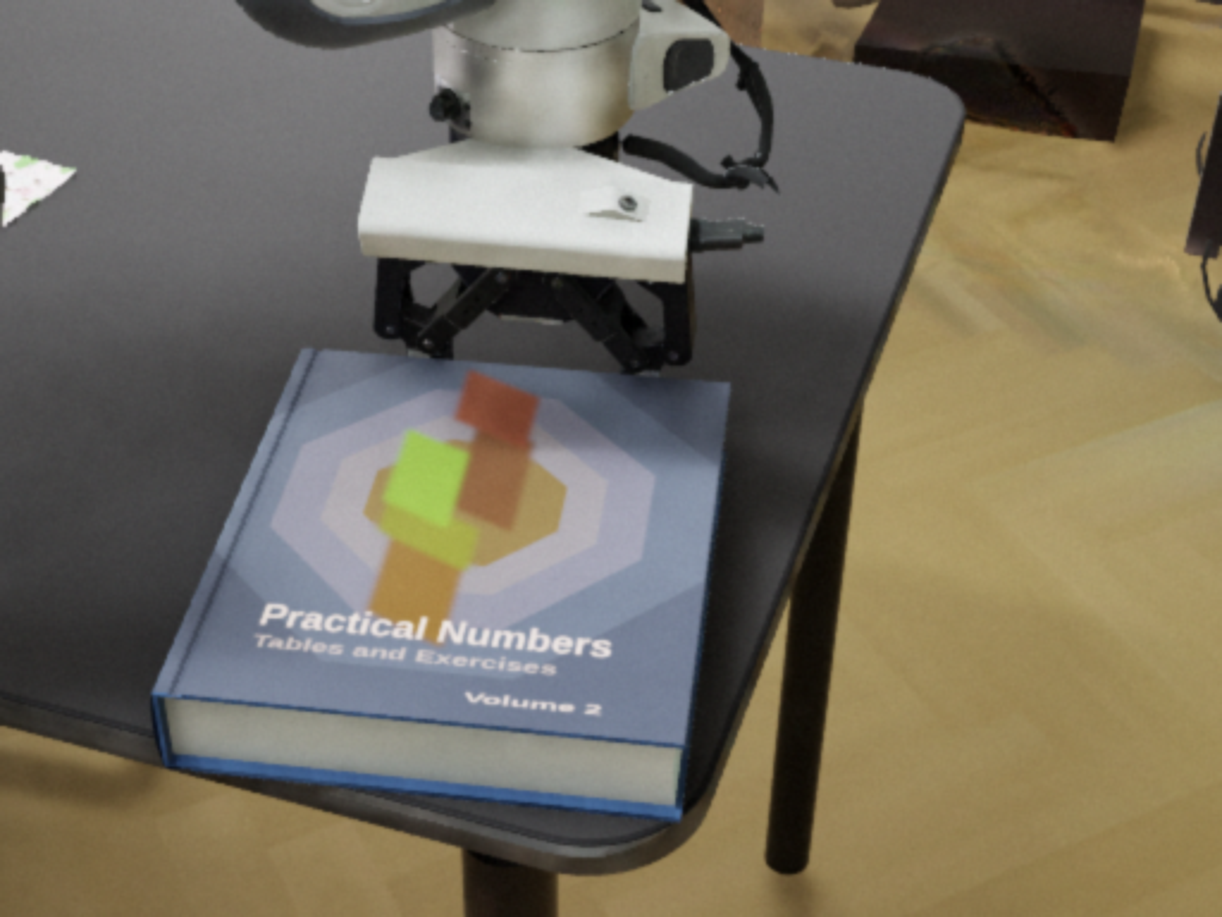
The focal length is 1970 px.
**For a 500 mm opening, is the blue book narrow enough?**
Yes

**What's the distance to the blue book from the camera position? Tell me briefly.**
The scene depth at the blue book is 780 mm.

